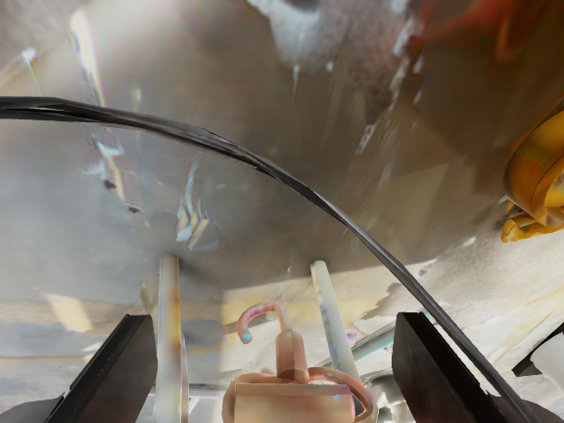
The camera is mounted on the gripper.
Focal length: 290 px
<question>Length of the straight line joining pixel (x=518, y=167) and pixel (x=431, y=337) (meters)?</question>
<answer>0.217m or so.</answer>
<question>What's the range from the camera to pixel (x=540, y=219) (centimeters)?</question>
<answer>23.6cm from the camera.</answer>
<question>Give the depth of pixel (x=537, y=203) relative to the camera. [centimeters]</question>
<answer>22.3cm.</answer>
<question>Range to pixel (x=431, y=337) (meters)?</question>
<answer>0.074m from the camera.</answer>
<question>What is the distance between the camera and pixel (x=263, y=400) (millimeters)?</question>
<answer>117mm, roughly.</answer>
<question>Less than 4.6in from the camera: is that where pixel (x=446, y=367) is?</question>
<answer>yes</answer>
